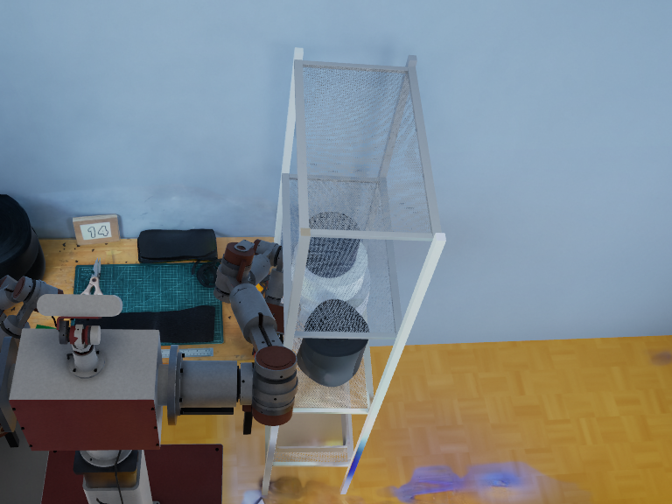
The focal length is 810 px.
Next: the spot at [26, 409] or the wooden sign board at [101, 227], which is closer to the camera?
The spot at [26, 409].
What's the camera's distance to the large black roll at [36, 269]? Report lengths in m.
2.44m.
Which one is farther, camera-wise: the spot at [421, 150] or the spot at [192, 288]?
The spot at [192, 288].
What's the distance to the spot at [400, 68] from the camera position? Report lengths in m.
2.09m.
